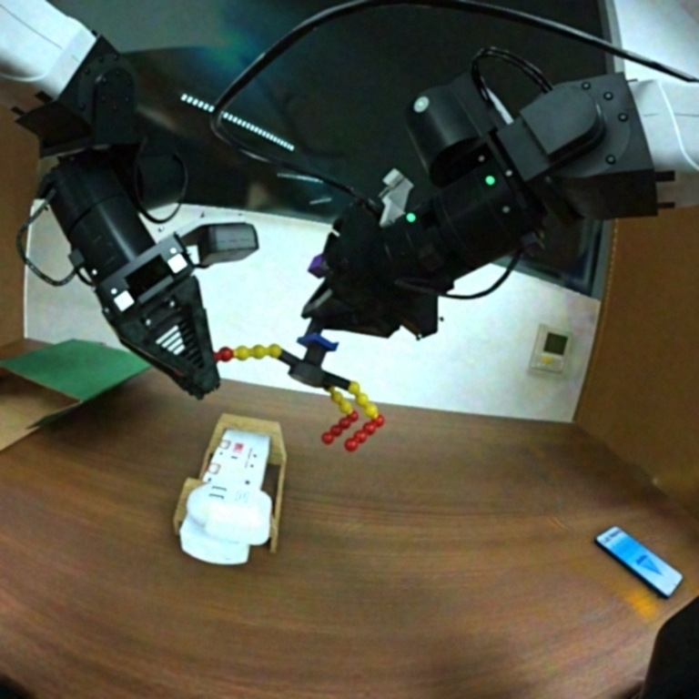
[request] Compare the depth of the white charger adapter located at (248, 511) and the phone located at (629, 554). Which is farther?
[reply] phone
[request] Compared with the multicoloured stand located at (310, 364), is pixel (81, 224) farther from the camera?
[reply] no
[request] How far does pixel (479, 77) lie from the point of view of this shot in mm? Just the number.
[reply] 151
